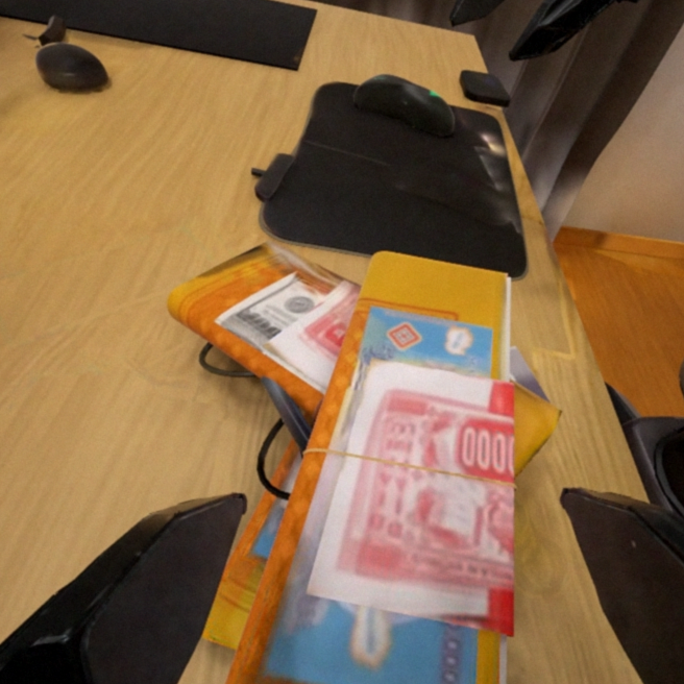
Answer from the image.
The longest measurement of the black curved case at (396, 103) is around 4.9 in.
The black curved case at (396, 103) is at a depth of 18.8 in.
